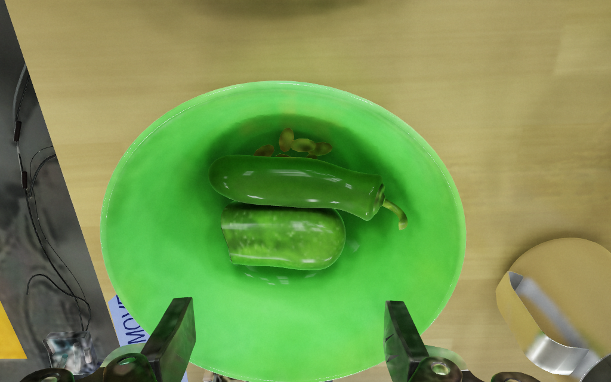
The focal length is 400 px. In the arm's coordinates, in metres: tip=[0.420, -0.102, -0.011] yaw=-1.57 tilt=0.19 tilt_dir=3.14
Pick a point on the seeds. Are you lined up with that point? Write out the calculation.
Seeds: at (311, 147)
Spot straight below the gripper: (293, 248)
Offset right in the image: about 0.010 m
Offset up in the image: about 0.043 m
Image right, in the arm's axes = (cos(yaw), sin(yaw)) = (cos(-1.57), sin(-1.57)) = (0.001, -1.000)
Image up, in the arm's axes = (-sin(yaw), cos(yaw)) = (1.000, 0.001)
Move = offset right * image right + offset up * image up = 0.010 * (0.001, -1.000) + 0.043 * (1.000, 0.001) = (0.043, -0.010) m
Target = tip + move = (0.420, -0.102) + (0.043, -0.010) = (0.463, -0.112) m
Distance to move = sqrt(0.043^2 + (-0.010)^2) = 0.044 m
Lined up (within 0.02 m)? 0.044 >= 0.02, so no
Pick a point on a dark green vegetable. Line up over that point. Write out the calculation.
Dark green vegetable: at (318, 179)
Spot straight below the gripper: (293, 248)
Offset right in the image: about 0.013 m
Offset up in the image: about 0.035 m
Image right, in the arm's axes = (cos(yaw), sin(yaw)) = (cos(-1.57), sin(-1.57)) = (0.001, -1.000)
Image up, in the arm's axes = (-sin(yaw), cos(yaw)) = (1.000, 0.001)
Move = offset right * image right + offset up * image up = 0.013 * (0.001, -1.000) + 0.035 * (1.000, 0.001) = (0.035, -0.013) m
Target = tip + move = (0.420, -0.102) + (0.035, -0.013) = (0.455, -0.115) m
Distance to move = sqrt(0.035^2 + (-0.013)^2) = 0.037 m
Lined up before moving (within 0.02 m)? 0.037 >= 0.02, so no
